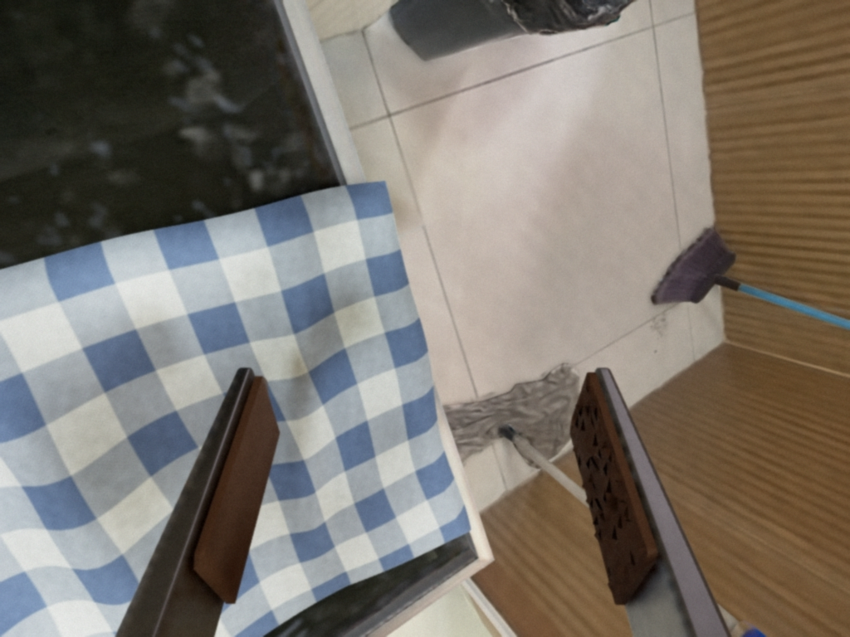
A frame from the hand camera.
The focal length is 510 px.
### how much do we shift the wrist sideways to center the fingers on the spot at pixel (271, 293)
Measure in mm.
Left by 60 mm.

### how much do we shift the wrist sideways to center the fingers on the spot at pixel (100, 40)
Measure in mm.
Left by 108 mm.

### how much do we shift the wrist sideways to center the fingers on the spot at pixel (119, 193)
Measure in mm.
Left by 108 mm.

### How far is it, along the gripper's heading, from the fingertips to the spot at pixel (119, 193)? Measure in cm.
7.5 cm.

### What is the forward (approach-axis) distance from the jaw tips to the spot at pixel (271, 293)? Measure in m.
0.066 m.

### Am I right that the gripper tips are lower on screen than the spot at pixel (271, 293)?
Yes.

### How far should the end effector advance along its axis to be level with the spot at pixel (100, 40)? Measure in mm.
97 mm.

